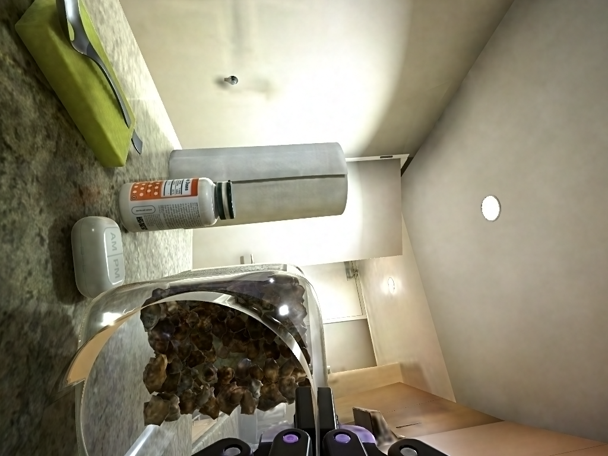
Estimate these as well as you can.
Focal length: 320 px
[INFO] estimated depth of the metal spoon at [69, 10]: 21 centimeters
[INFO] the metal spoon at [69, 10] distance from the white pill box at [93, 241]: 15 centimeters
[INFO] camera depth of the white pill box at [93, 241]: 22 centimeters
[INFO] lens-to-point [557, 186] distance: 149 centimeters
